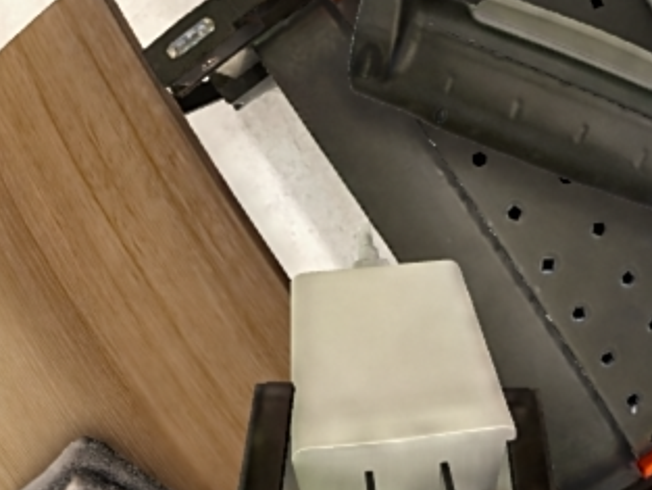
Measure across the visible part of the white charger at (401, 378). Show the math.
True size ≈ 3.6 cm
Edges: (292, 378), (497, 378)
Size in pixels = 497 - 292 = 205 px
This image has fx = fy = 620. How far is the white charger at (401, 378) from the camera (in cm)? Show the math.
Distance from the camera = focal length × true size / size in pixels = 620 × 3.6 / 205 = 10.9 cm
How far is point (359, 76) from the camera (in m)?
0.196
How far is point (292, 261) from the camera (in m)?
1.018
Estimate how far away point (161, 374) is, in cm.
30.4
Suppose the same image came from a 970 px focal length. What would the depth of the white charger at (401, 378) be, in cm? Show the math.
Distance from the camera = focal length × true size / size in pixels = 970 × 3.6 / 205 = 17.0 cm
